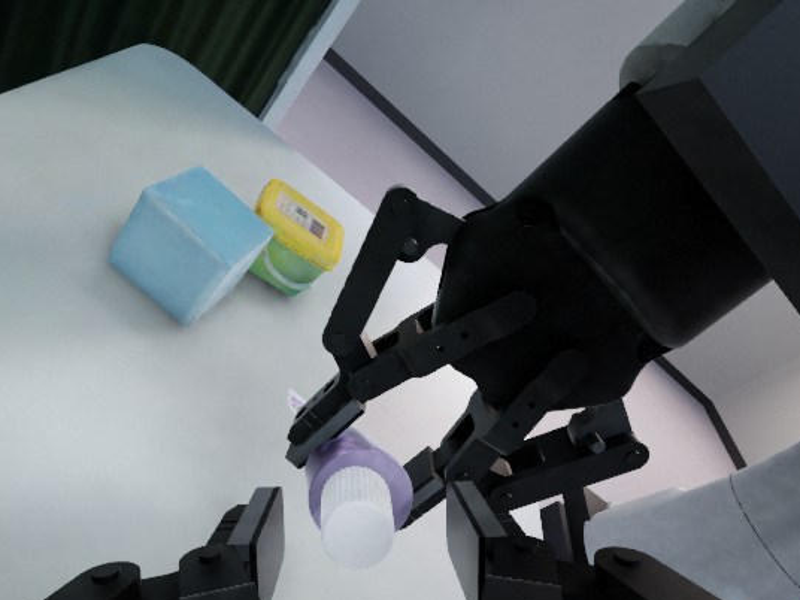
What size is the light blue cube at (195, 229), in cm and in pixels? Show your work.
Real size ≈ 9.5 cm
Opposite edges: (143, 292), (229, 190)
Apparent size = sqrt((229 - 143)^2 + (292 - 190)^2) = 133 px
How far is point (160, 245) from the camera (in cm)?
33.9
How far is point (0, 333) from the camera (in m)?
0.284
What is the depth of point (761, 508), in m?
0.425
